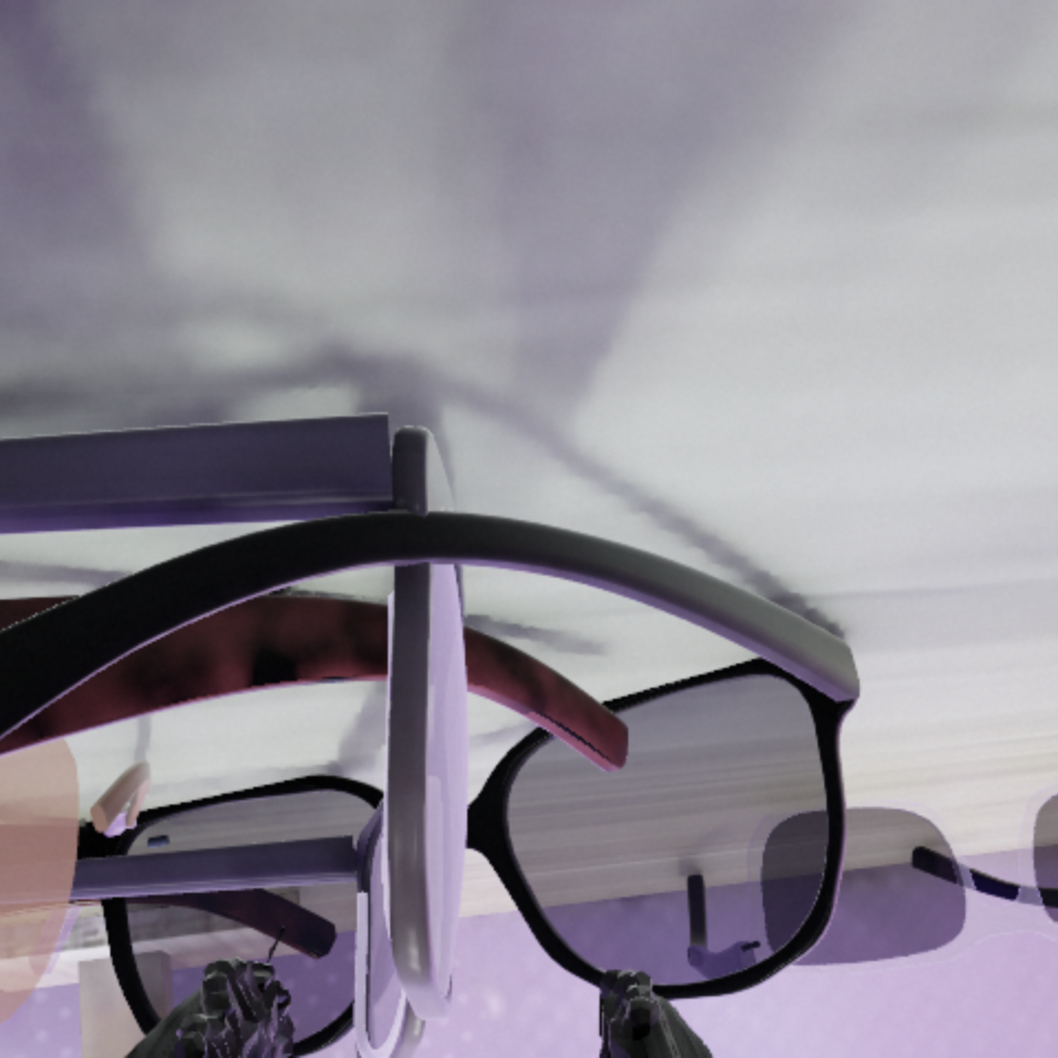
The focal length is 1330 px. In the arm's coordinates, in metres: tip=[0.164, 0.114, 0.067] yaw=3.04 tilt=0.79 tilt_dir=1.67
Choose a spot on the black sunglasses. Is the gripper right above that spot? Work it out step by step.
Black sunglasses: pixel (695, 805)
Going straight down, the gripper lands at: (433, 992)
Error right in the picture ≈ 0.040 m
Error up in the picture ≈ -0.097 m, after correcting for the viewing angle (in raw pixels, the point is above the landing spot)
Picture right, in the arm's axes = (cos(yaw), sin(yaw)) = (cos(3.04), sin(3.04)) = (-0.995, 0.101)
Picture up, in the arm's axes = (-sin(yaw), cos(yaw)) = (-0.101, -0.995)
Move = error right × picture right + error up × picture up = 0.040 × (-0.995, 0.101) + (-0.097) × (-0.101, -0.995) = (-0.030, 0.101) m
Goal = tip + move = (0.164, 0.114) + (-0.030, 0.101) = (0.134, 0.215) m
Distance to move = √((-0.030)² + 0.101²) = 0.105 m
Lined up (within 0.02 m)? 0.105 ≥ 0.02, so no
